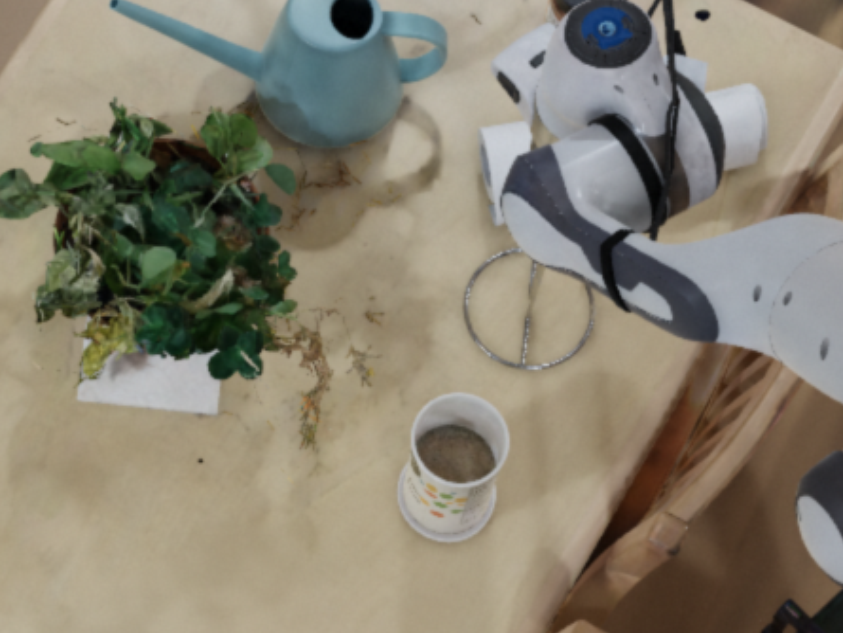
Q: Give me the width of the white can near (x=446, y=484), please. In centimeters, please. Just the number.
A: 8
